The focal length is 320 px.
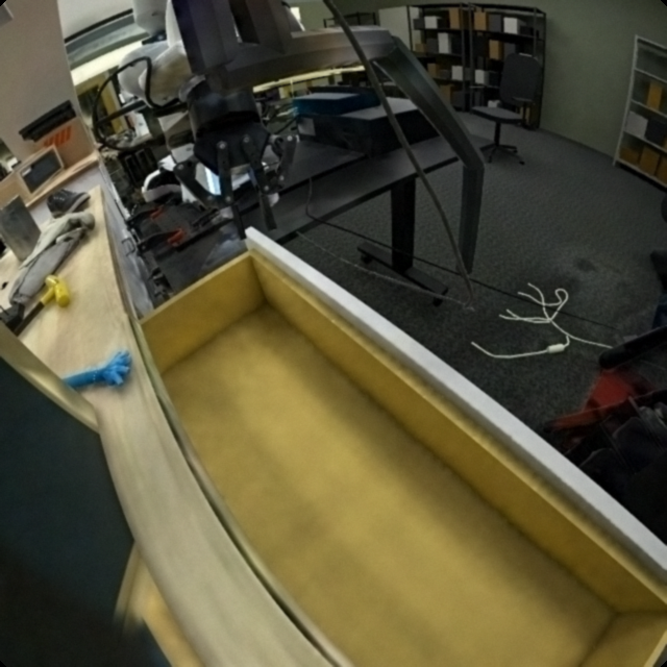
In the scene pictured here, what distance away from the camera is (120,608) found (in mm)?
93

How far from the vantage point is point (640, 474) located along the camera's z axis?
47.5cm

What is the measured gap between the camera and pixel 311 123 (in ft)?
2.81

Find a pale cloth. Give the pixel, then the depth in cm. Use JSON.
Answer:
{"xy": [78, 222], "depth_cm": 47.5}

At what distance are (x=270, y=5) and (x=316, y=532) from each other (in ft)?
1.42

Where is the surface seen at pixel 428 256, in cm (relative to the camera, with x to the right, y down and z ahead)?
(51.2, -41.1, 164.4)

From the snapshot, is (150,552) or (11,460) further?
(150,552)

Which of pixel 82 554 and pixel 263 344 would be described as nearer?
pixel 82 554

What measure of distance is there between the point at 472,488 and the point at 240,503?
258 millimetres

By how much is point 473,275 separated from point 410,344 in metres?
1.42

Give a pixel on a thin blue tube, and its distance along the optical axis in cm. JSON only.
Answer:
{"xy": [113, 377], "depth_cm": 23.1}

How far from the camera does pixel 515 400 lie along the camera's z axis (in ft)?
3.50

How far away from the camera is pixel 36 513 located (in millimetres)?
90

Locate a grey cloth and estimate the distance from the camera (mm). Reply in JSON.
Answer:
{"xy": [31, 282], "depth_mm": 379}

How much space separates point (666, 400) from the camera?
80.7cm

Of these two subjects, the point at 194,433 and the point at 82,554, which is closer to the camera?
the point at 82,554

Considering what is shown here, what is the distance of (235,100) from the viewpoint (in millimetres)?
248

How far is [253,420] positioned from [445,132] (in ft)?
1.33

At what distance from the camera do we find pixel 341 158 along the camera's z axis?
773 millimetres

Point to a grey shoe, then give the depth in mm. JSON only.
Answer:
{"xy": [65, 204], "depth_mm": 634}

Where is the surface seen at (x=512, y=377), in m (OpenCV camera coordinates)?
(0.706, 0.175, 1.130)
